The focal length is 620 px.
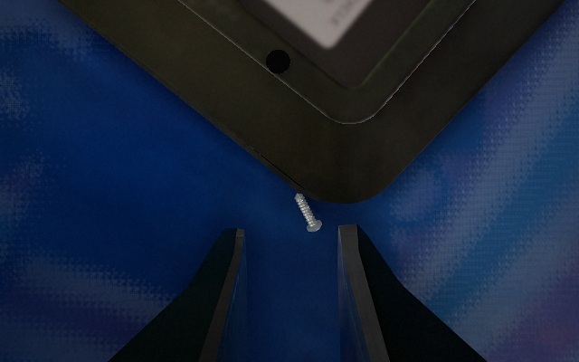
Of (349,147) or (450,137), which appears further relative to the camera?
(450,137)

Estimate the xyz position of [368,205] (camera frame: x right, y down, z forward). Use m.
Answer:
(0.020, 0.006, 0.155)

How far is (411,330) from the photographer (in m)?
0.102

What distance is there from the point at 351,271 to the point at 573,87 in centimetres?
6.9

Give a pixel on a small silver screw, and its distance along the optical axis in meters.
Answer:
(313, 223), 0.154 meters

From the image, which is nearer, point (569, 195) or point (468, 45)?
point (468, 45)

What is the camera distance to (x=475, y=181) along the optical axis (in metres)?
0.152

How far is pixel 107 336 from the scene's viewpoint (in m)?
0.171

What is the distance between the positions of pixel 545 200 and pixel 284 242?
0.214 feet

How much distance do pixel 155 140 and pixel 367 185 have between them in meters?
0.053

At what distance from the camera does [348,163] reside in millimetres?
130

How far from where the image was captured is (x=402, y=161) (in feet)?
0.431

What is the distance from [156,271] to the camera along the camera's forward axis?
163 millimetres

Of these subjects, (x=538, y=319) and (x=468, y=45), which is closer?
(x=468, y=45)

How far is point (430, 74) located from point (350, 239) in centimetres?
3.8

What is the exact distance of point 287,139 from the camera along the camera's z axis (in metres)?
0.129

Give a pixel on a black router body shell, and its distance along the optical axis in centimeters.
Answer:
(291, 181), 13.5 centimeters

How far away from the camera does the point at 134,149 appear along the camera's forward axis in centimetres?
15.1

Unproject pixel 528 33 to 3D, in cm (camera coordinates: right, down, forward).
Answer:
(4.6, -2.9, 12.1)
